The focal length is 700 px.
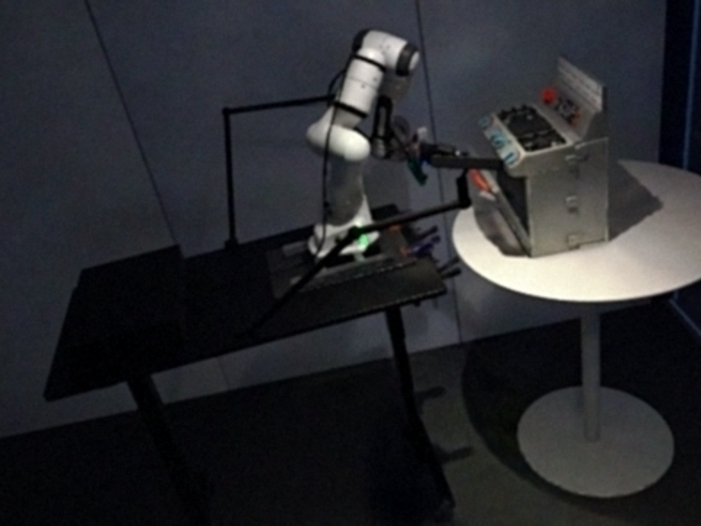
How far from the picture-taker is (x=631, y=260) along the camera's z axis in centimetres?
216.8

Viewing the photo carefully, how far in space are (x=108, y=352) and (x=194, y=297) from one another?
1.151 feet

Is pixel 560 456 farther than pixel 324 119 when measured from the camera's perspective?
Yes

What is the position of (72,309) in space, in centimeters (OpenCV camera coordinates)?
(-88.4, 14.6, 218.3)

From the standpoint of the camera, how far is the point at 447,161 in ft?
5.611

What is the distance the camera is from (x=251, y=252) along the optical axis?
2469mm

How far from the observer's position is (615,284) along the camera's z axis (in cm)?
208.7

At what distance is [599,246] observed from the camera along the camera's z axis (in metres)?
2.264

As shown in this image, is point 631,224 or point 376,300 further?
point 631,224

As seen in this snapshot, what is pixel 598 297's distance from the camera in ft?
6.730

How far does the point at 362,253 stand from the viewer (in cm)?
224.3

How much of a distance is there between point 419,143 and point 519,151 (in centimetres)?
44.1

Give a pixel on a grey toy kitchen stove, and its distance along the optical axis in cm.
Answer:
(568, 164), 210.5 cm

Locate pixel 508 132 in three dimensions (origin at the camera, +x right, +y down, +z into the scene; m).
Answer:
(0.501, -0.414, 2.238)

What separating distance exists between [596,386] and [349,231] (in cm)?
154.3

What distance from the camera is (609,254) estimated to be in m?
2.214

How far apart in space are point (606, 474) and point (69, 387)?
2029 millimetres

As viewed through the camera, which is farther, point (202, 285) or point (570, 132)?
point (202, 285)
